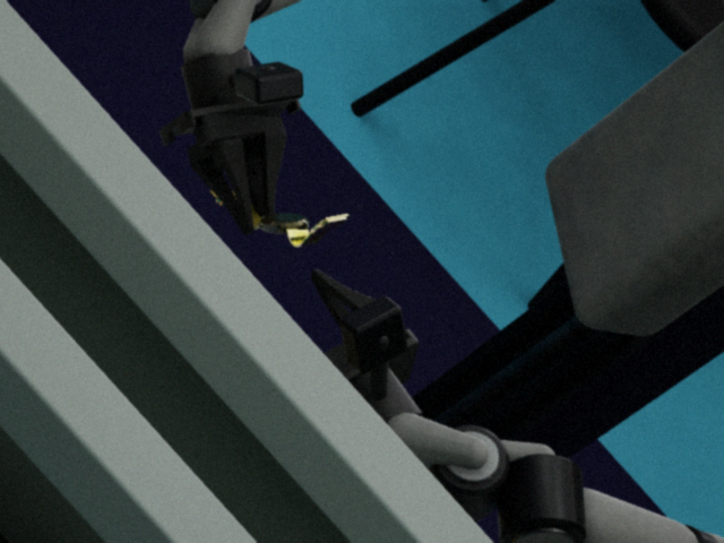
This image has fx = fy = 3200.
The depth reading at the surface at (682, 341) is 289 centimeters.
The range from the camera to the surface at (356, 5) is 416 centimeters.
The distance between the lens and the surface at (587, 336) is 294 centimeters.
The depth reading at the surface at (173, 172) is 383 centimeters.
